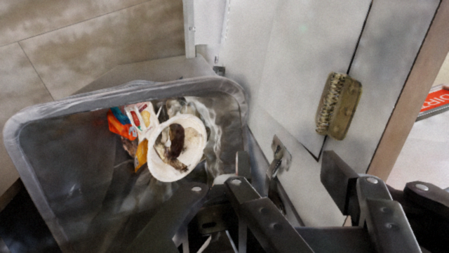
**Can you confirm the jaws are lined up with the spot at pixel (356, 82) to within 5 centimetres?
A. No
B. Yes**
A.

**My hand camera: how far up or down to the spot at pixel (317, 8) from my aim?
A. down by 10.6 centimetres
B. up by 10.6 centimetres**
B.

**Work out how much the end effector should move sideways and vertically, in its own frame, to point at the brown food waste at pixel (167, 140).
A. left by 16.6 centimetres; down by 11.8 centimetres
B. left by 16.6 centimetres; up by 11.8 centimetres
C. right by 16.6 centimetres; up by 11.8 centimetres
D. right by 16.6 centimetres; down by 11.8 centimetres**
A.

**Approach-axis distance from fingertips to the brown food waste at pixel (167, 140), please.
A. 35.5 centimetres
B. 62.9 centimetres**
A.

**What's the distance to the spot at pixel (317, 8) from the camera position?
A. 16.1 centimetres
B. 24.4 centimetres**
B.

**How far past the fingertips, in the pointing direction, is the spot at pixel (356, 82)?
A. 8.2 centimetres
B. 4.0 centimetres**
B.

